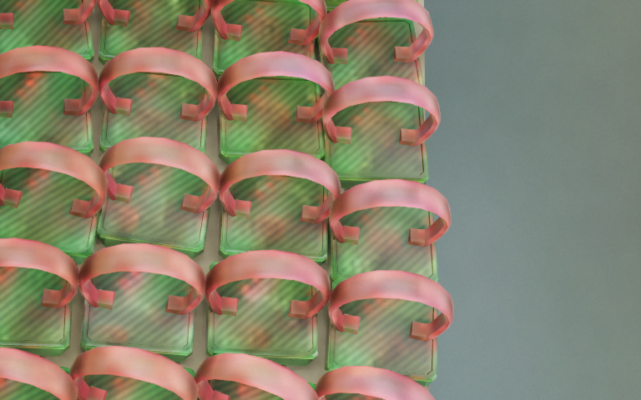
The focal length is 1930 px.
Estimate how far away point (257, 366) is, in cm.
72.4
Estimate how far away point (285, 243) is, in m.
0.797
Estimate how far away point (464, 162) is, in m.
0.989
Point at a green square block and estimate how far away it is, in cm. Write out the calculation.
Position in the image: (122, 289)
Opposite edges: (81, 293), (196, 307)
Size in the image = sqrt((196 - 81)**2 + (307 - 293)**2) = 116 px
True size ~ 4.6 cm
Distance = focal length * true size / size in the image = 1930 * 4.6 / 116 = 76.5 cm
